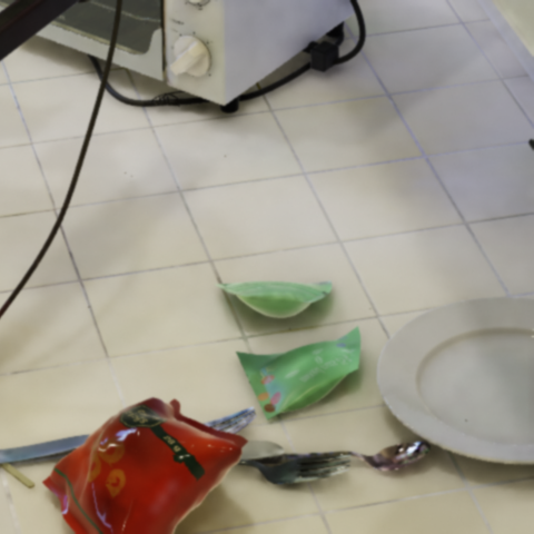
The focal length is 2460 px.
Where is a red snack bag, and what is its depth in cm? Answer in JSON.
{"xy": [168, 467], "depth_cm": 172.8}
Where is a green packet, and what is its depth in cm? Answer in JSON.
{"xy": [258, 294], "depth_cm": 194.7}
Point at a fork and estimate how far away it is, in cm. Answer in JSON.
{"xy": [282, 472], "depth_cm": 181.9}
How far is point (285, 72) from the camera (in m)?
2.313
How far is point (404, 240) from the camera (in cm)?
207.7
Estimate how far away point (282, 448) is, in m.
1.839
